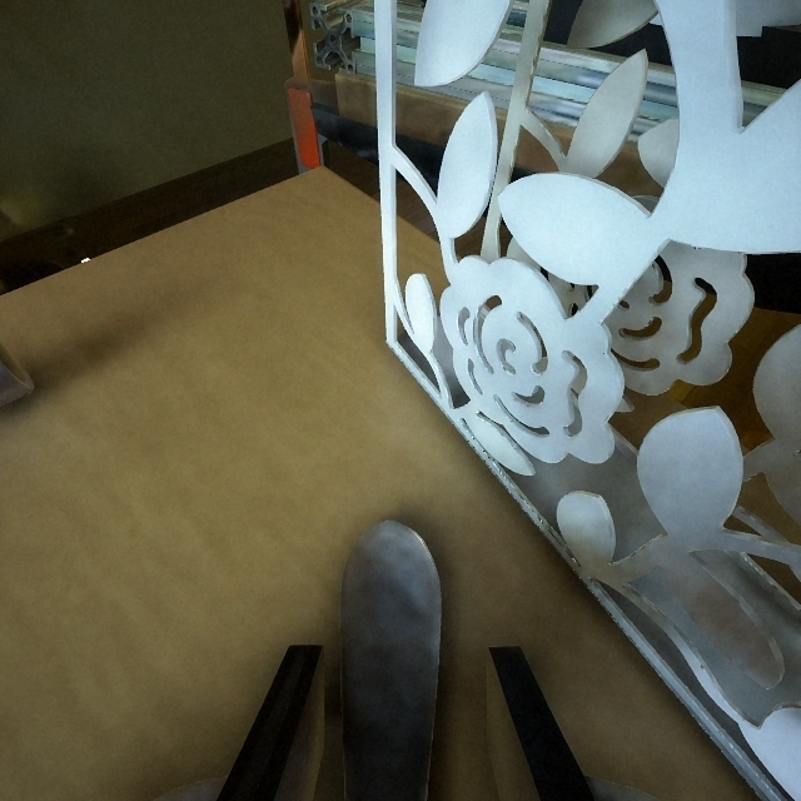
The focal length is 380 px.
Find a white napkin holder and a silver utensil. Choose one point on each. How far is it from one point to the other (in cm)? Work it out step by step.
White napkin holder: at (692, 588), depth: about 6.6 cm
Silver utensil: at (398, 667), depth: about 8.3 cm
Offset across the image: about 5.8 cm
Depth offset = 8.3 - 6.6 = 1.7 cm
Distance = sqrt(offset across the image^2 + depth offset^2) = sqrt(5.8^2 + 1.7^2) = 6.0 cm
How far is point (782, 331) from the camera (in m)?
1.172
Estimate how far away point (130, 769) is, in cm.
7.8
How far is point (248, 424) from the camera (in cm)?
12.1
